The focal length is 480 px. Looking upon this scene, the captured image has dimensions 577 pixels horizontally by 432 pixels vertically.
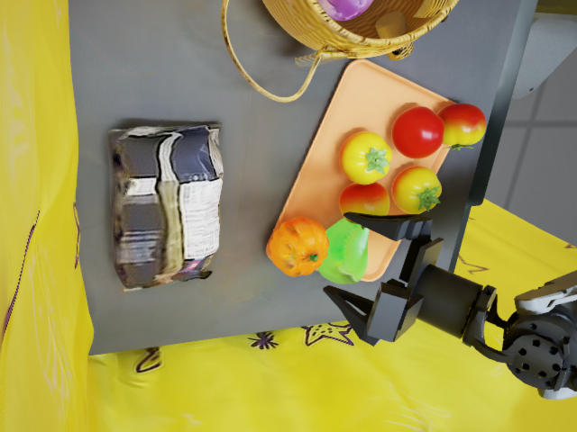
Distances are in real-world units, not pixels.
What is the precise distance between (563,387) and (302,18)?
0.41 metres

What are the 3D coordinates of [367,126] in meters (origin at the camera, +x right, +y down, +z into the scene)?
(0.111, -0.127, 0.677)

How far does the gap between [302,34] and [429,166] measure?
0.34 meters

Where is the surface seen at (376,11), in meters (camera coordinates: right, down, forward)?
(0.109, -0.253, 0.592)

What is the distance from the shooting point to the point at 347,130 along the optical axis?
0.67 meters

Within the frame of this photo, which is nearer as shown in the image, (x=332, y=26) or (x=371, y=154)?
(x=332, y=26)

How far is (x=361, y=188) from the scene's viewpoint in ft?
2.16

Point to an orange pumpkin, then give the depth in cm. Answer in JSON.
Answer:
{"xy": [304, 248], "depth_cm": 63.9}

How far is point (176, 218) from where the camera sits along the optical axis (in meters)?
0.57

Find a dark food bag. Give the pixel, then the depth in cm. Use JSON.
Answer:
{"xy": [163, 180], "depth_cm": 54.9}

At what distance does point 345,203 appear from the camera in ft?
2.18

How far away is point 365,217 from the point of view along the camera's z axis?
50.5cm

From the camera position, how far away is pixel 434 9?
551 millimetres

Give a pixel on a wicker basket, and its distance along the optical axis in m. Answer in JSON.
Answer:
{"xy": [393, 22], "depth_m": 0.547}

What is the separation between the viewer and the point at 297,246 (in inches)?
25.07

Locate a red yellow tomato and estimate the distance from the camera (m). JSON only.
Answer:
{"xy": [416, 182], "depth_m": 0.681}

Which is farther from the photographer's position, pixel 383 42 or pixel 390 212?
pixel 390 212

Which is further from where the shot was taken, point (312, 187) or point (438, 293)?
point (312, 187)

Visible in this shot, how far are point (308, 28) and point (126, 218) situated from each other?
0.29 m

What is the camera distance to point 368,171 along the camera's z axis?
2.086ft

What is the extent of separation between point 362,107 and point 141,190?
0.32 metres
